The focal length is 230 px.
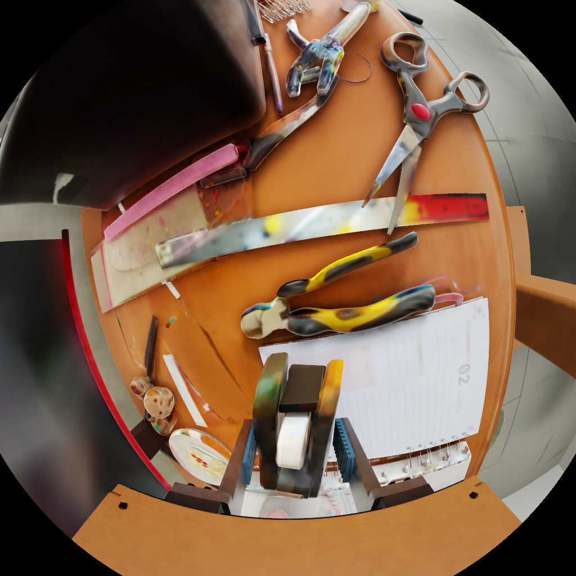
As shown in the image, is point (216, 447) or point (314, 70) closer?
point (314, 70)

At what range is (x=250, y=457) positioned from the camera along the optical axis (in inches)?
4.19

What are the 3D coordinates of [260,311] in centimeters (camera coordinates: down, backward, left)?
(1.9, -18.7, 2.3)

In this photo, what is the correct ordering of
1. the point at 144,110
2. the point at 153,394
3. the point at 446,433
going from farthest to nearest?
the point at 153,394 → the point at 446,433 → the point at 144,110

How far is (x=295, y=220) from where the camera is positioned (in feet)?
0.59

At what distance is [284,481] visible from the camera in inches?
4.81

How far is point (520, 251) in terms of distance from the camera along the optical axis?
523mm

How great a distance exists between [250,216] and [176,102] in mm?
112

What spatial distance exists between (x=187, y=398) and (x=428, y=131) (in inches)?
14.86

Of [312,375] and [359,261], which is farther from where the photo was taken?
[359,261]

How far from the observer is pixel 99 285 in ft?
0.80

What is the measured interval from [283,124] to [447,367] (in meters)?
0.26

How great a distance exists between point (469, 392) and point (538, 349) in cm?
37.2

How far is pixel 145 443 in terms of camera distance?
236 mm

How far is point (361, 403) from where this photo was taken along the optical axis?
0.18 meters

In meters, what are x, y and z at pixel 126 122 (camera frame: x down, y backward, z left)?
(-0.117, -0.103, 0.115)

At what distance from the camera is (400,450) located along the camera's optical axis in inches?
7.07
